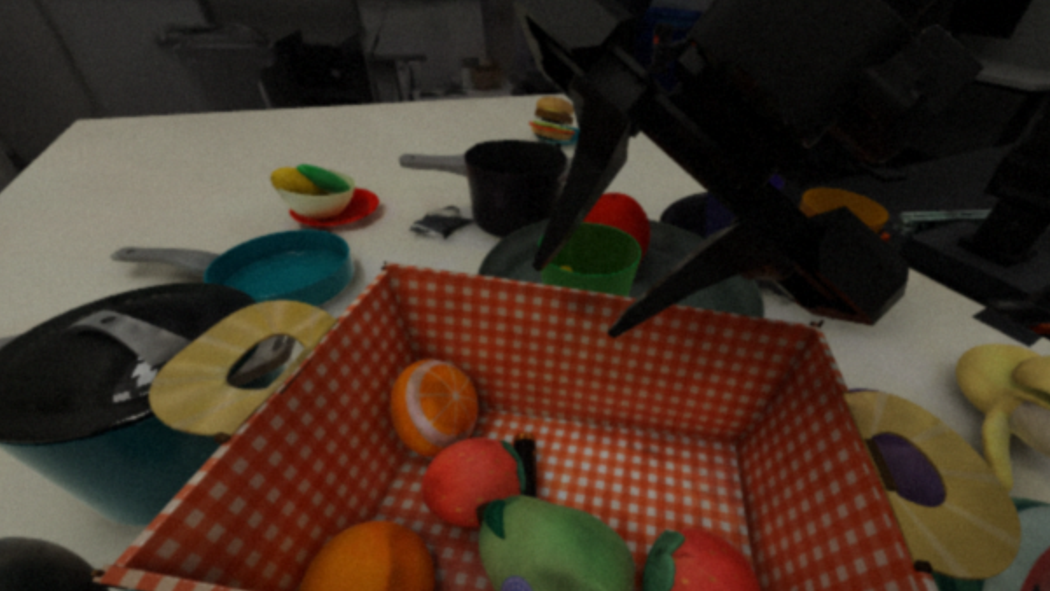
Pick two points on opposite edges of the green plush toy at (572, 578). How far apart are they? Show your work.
True span: about 6.6 cm
Edges: (480, 561), (632, 589)
Apparent span = sqrt((632 - 480)^2 + (589 - 561)^2) = 155 px
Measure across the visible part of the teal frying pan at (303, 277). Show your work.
True span: about 21.4 cm
Edges: (110, 256), (354, 270)
Apparent span = sqrt((354 - 110)^2 + (270 - 256)^2) = 244 px
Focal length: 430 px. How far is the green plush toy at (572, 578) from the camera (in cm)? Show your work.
Depth = focal length * true span / apparent span = 430 * 6.6 / 155 = 18.3 cm
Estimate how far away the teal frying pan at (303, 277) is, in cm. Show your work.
Depth = focal length * true span / apparent span = 430 * 21.4 / 244 = 37.7 cm
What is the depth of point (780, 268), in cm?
16.4
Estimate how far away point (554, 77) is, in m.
0.215
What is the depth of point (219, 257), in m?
0.386
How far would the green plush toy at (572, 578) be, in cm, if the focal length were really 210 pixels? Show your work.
Depth = focal length * true span / apparent span = 210 * 6.6 / 155 = 8.9 cm
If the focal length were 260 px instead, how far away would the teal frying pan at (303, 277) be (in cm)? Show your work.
Depth = focal length * true span / apparent span = 260 * 21.4 / 244 = 22.8 cm
